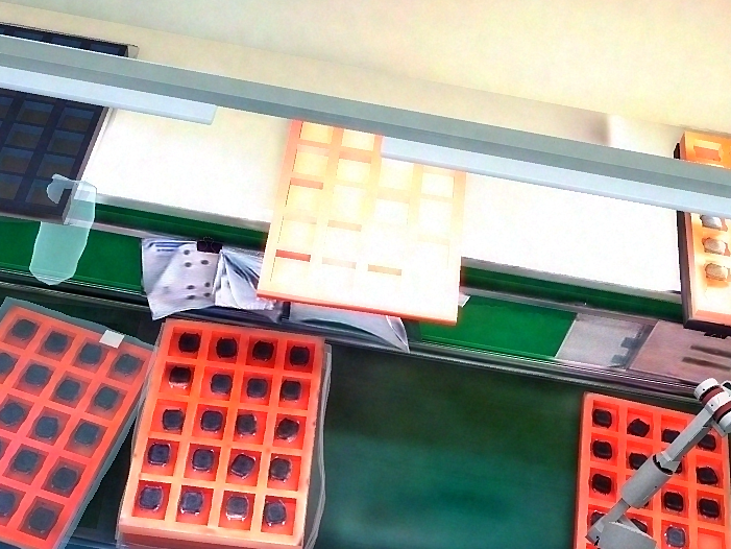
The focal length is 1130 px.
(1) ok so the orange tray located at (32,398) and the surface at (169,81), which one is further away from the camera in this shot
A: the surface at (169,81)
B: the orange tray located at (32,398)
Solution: B
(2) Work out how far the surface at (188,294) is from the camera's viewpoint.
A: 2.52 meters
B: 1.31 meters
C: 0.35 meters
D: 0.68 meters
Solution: A
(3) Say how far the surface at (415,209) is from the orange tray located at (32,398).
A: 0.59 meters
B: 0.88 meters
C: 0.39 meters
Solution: B
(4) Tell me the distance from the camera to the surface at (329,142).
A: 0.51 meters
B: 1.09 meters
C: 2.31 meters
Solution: C
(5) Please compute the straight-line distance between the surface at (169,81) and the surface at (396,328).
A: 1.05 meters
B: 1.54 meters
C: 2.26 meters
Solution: A
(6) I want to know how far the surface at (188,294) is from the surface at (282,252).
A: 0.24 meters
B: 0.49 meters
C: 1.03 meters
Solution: B
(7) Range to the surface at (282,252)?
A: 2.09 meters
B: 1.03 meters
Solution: A
